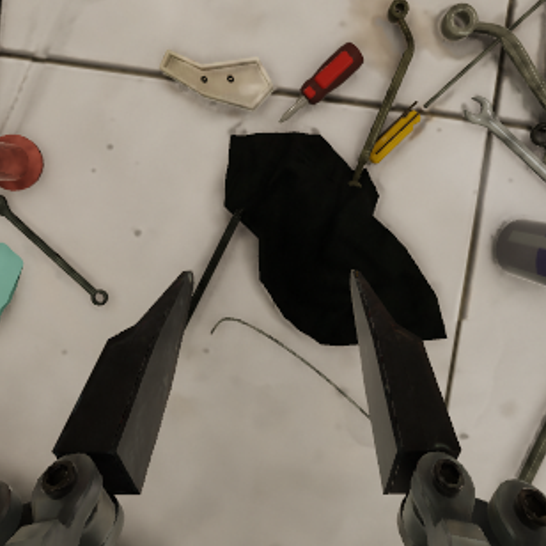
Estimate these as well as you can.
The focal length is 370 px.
Input: Estimate depth: the black cloth @ [282, 172]. I need it in cm. Answer in JSON.
Output: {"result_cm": 25.9}
Input: What distance is the surface at [91, 525] from the camera at? I need it in cm. Answer in JSON.
Output: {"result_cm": 7.8}
Input: Find the distance between the surface at [245, 403] and the camera. I need it in cm. Answer in JSON.
Output: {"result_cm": 32.2}
Input: Estimate depth: the surface at [387, 57]. I need it in cm. Answer in JSON.
Output: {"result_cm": 25.0}
Input: In this photo, does the cream bracket @ [243, 89] lie less than 36 cm from the point the shot was taken from? Answer in JSON.
Output: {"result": true}
Input: What is the distance between the camera and the surface at [105, 87]? I need it in cm. Answer in JSON.
Output: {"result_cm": 26.6}
